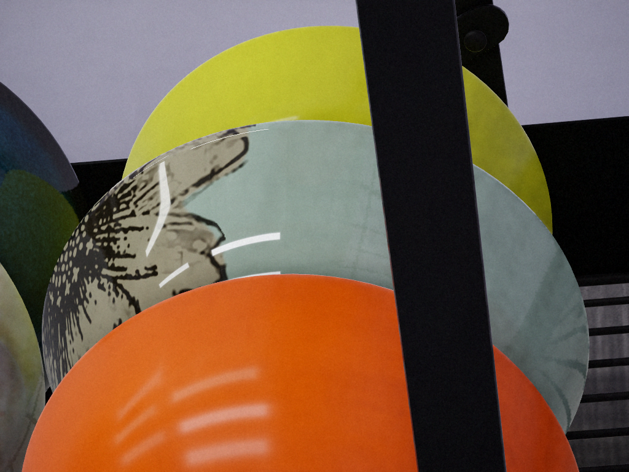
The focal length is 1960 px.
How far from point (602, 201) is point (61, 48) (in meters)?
0.314

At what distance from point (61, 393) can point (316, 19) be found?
421 millimetres

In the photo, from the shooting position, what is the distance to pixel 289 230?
1.271 ft

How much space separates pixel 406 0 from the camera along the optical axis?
0.236m

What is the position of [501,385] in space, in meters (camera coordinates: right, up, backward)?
(0.034, -0.027, -0.357)

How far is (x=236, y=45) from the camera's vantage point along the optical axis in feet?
1.604

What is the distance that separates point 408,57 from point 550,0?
0.529 m

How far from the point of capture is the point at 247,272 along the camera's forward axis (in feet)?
1.263

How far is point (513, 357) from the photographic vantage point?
39.7 cm

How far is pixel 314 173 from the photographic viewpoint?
0.395 metres

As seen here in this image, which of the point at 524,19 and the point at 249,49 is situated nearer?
the point at 249,49

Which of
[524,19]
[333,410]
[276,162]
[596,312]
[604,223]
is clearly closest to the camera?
[333,410]

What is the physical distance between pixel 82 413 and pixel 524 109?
44.8cm

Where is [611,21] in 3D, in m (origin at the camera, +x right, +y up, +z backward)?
(0.115, 0.083, -0.758)

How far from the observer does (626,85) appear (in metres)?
0.768

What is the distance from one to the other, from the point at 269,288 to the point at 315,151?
4.9 cm

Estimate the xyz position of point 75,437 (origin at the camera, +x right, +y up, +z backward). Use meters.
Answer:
(-0.043, -0.036, -0.352)

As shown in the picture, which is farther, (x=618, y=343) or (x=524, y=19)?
(x=524, y=19)

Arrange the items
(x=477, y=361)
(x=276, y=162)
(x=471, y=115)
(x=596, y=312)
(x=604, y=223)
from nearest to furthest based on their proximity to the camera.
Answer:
(x=477, y=361) < (x=276, y=162) < (x=471, y=115) < (x=604, y=223) < (x=596, y=312)

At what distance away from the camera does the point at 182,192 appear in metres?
0.400

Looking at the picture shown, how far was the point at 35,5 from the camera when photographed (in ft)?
2.564

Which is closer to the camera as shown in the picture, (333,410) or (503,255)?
(333,410)

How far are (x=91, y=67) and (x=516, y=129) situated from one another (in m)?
0.333
